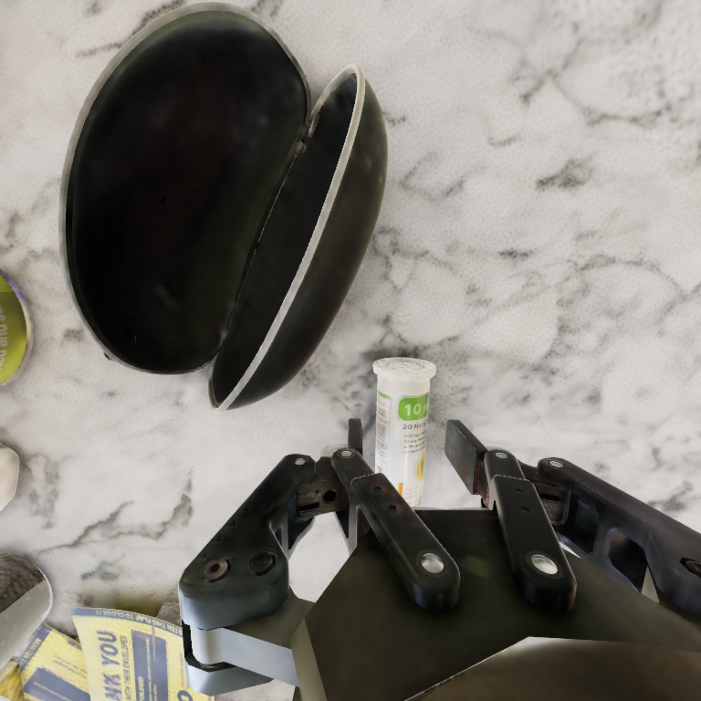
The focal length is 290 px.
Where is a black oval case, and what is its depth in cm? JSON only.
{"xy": [170, 271], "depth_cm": 15.6}
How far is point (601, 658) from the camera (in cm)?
3.1
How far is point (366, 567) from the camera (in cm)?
7.0
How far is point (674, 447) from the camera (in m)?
0.186
